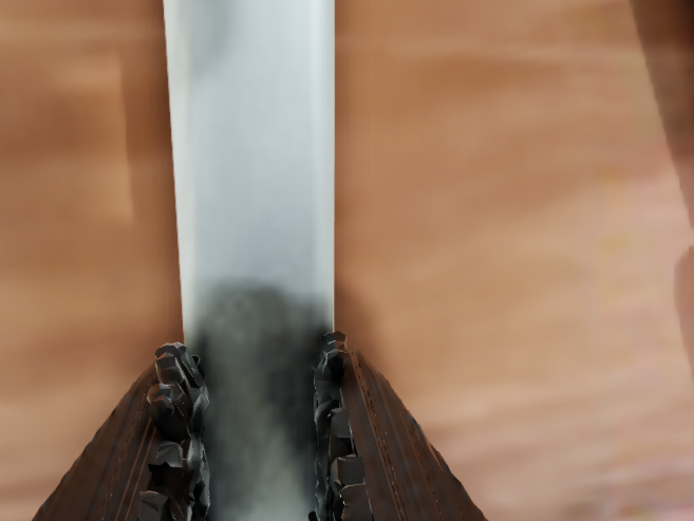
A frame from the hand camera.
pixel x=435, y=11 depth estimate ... 10 centimetres
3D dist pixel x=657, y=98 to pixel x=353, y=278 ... 3 centimetres
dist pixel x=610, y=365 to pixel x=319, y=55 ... 5 centimetres
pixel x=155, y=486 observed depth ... 7 centimetres
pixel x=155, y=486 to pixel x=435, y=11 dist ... 5 centimetres
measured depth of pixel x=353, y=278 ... 11 centimetres
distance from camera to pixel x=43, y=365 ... 11 centimetres
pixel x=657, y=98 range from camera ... 10 centimetres
